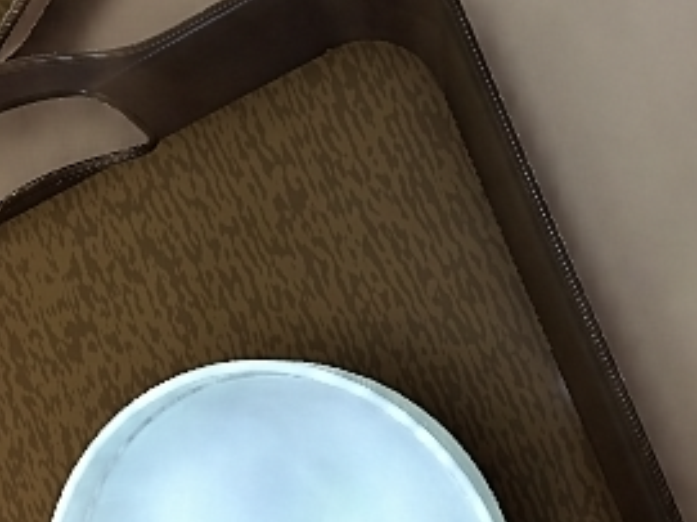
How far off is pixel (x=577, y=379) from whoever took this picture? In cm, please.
20.3cm

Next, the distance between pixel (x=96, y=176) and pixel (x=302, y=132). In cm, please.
6.9cm

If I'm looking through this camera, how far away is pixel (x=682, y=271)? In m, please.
0.206m

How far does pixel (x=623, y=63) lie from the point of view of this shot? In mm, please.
211mm

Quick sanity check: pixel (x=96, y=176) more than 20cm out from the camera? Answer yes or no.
yes

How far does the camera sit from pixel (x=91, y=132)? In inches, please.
10.7in

